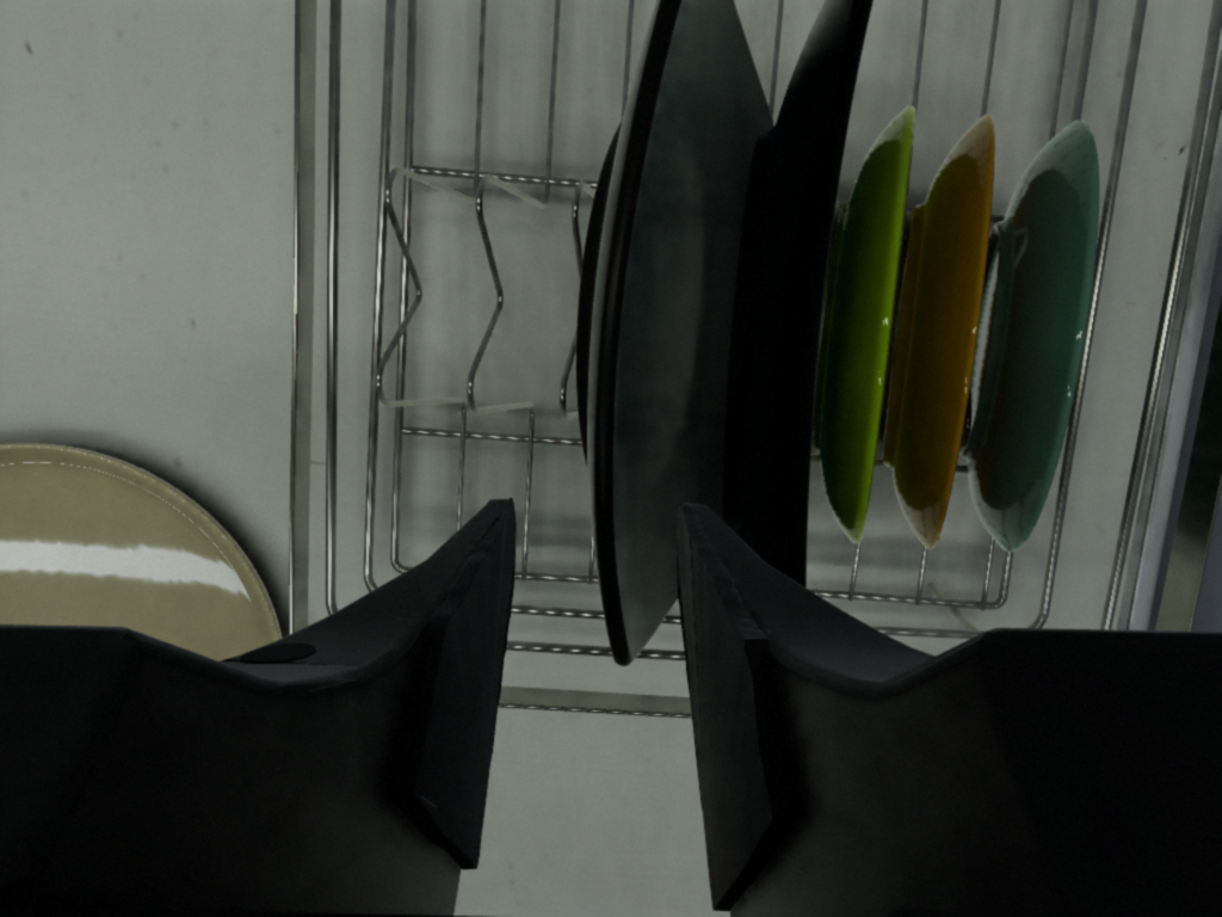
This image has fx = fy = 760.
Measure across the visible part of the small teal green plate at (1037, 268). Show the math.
Physical size ≈ 13.8 cm
Edges: (1001, 547), (1059, 132)
Size in the image = √((1059 - 1001)² + (547 - 132)²) = 419 px
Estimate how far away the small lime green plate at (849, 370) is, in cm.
24.1
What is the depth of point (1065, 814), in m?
0.03
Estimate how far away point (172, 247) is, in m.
0.34
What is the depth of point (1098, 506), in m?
0.38
